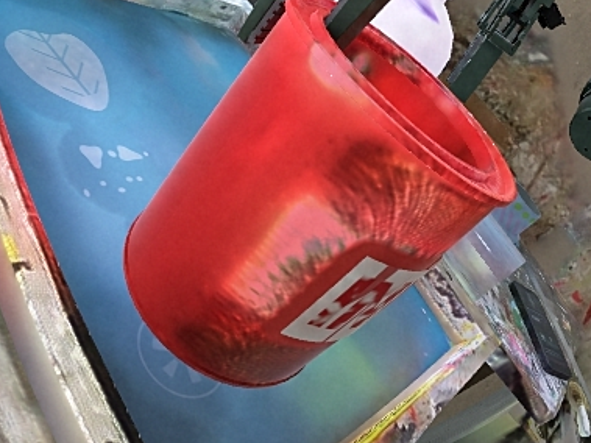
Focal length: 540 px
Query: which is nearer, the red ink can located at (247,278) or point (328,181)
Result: Point (328,181)
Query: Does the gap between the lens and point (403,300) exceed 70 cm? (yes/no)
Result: No
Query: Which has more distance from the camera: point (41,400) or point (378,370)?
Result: Point (378,370)
